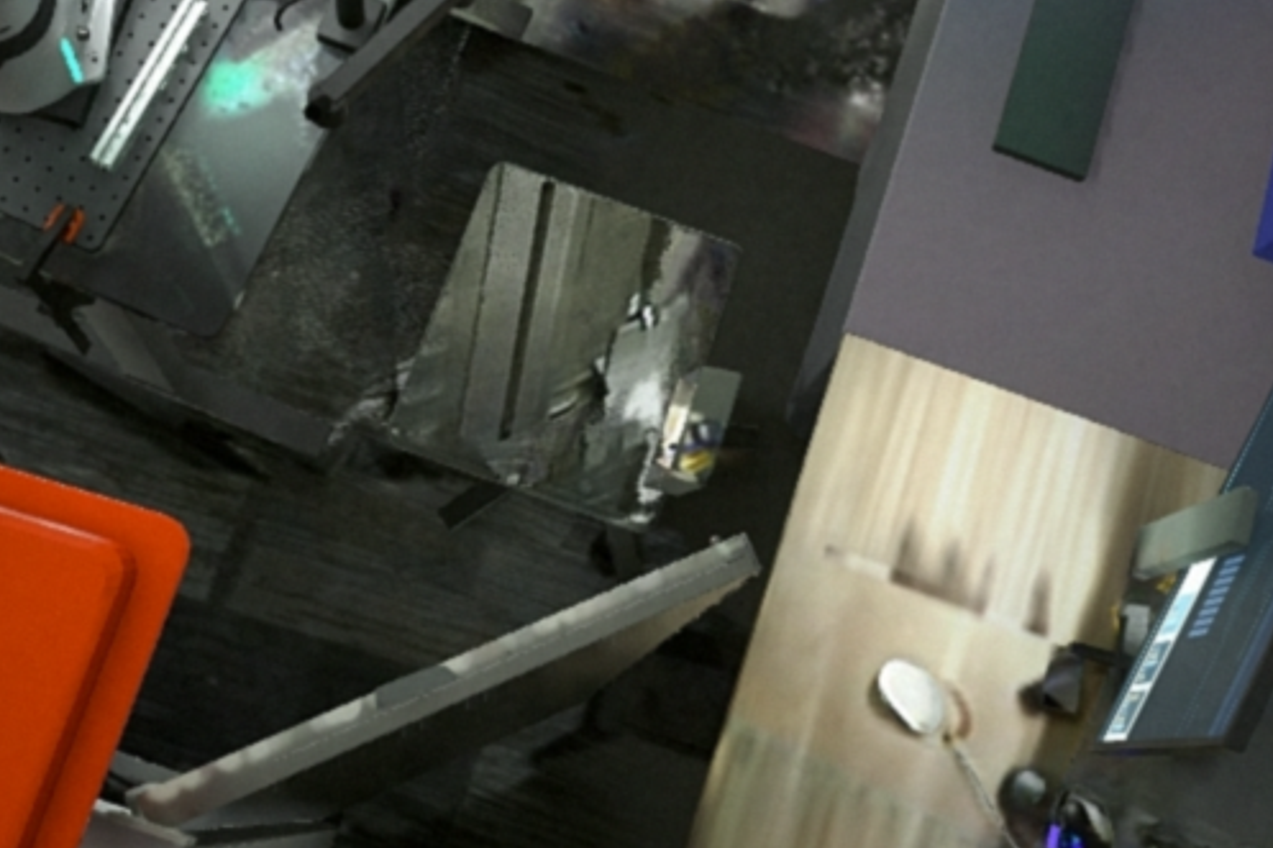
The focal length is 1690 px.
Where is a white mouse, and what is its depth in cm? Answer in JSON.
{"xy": [908, 705], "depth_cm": 211.8}
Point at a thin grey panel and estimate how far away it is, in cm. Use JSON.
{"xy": [464, 687], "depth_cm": 109.3}
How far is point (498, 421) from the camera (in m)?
2.428
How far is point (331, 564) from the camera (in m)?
2.822
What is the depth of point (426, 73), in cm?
311.5
